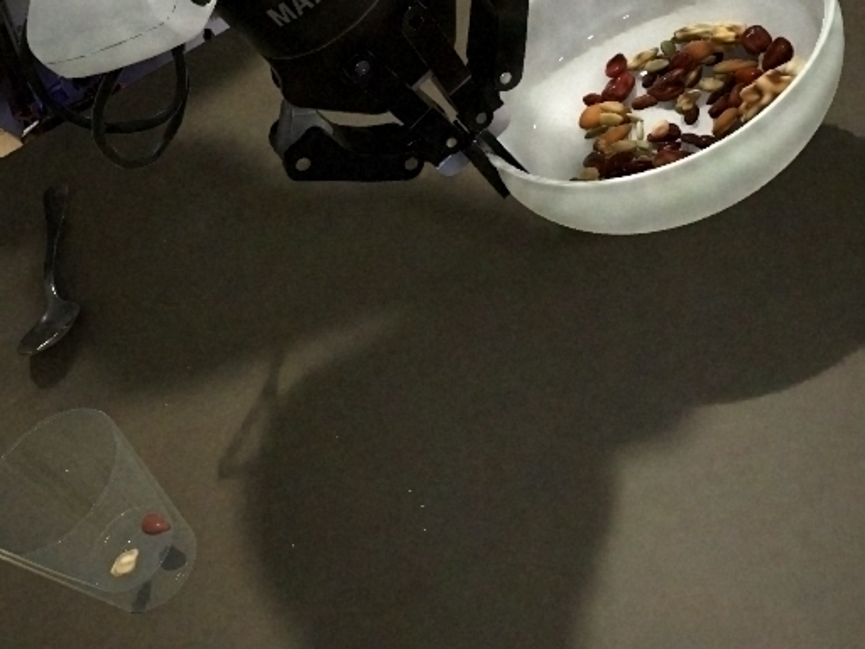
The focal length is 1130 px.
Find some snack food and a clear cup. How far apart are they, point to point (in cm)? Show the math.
Snack food: pixel (669, 73), depth ~ 52.8 cm
Clear cup: pixel (115, 526), depth ~ 48.8 cm
Gap in the image plane ~ 32.1 cm
Depth gap = 52.8 - 48.8 = 4.0 cm
Straight-line distance = sqrt(gap in the image plane**2 + depth gap**2) = sqrt(32.1**2 + 4.0**2) = 32.3 cm
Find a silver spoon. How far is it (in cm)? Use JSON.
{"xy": [49, 333], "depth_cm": 70.6}
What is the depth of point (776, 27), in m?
0.513
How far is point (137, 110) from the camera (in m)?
0.845
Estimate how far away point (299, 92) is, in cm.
42.7
